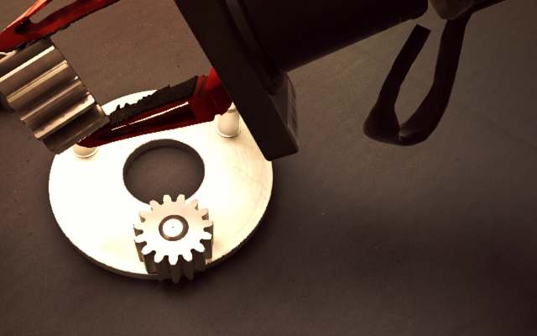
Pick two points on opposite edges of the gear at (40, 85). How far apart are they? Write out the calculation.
True size: about 4.1 cm
Opposite edges: (15, 50), (80, 140)
Size in pixels = sqrt((80 - 15)^2 + (140 - 50)^2) = 111 px
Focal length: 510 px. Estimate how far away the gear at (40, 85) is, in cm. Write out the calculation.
Distance from the camera = focal length * true size / size in pixels = 510 * 4.1 / 111 = 18.8 cm
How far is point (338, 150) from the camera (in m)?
0.351
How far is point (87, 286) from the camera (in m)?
0.282
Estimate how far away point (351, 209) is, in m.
0.325
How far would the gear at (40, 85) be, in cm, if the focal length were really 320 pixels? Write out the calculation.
Distance from the camera = focal length * true size / size in pixels = 320 * 4.1 / 111 = 11.8 cm
